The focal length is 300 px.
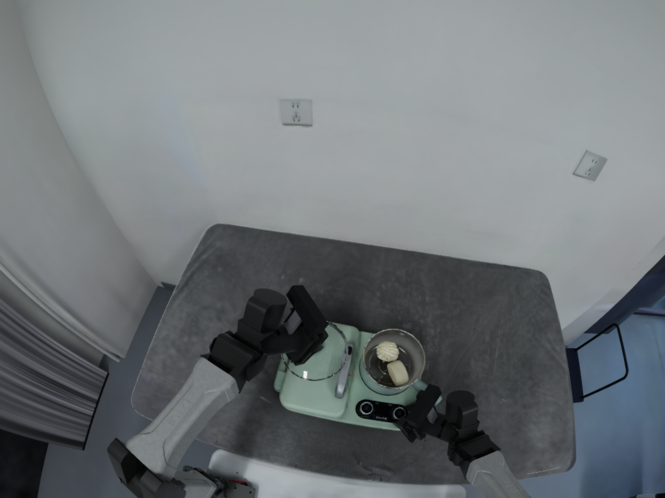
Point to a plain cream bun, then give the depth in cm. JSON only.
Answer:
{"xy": [402, 375], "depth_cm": 67.4}

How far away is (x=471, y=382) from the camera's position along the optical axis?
77.2 cm

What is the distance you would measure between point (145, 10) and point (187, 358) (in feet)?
3.285

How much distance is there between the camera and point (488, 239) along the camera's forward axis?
972mm

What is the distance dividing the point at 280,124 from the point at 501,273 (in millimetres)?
927

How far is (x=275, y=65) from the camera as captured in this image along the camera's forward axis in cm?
63.7

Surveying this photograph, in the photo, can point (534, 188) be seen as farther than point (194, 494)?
Yes

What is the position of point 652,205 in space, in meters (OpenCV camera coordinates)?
(1.162, -0.159, 0.646)

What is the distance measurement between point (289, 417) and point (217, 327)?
1.167 feet

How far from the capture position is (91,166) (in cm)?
99.5

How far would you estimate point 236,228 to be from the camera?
3.688ft

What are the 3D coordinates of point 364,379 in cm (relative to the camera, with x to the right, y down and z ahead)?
(8.1, 33.0, 71.5)

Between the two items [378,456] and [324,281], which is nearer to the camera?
[378,456]

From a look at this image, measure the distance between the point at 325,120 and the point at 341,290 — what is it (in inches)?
20.64

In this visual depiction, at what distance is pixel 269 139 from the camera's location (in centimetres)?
81.5

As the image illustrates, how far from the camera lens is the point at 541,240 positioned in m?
0.916

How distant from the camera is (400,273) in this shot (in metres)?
1.014

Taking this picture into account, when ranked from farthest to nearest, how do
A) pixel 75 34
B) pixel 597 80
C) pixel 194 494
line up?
pixel 75 34 > pixel 597 80 > pixel 194 494
